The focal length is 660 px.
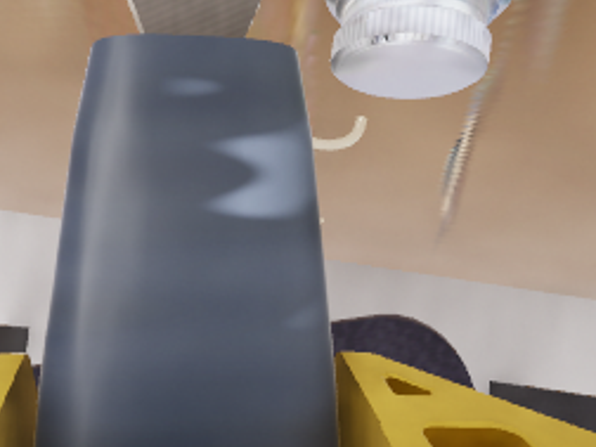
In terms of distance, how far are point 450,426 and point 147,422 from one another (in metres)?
0.034

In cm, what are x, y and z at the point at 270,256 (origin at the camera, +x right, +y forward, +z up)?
(-0.4, 8.1, -0.4)

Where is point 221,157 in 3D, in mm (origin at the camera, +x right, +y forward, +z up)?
(-10, 82, 8)

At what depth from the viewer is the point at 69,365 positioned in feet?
0.239

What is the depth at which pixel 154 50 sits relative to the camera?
0.083 meters

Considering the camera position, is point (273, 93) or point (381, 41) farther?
point (381, 41)

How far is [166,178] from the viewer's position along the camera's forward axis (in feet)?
0.261

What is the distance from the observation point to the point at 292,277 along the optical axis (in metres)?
0.081

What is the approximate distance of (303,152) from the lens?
0.284ft

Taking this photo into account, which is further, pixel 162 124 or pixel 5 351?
pixel 5 351

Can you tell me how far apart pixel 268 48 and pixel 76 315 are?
0.137 ft

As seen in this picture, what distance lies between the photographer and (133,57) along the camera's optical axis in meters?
0.083

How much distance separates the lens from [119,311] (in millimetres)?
75

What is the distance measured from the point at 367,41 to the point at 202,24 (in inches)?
7.54

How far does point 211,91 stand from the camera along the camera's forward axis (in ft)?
0.274

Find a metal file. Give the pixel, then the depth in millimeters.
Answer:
(169, 157), 80 millimeters
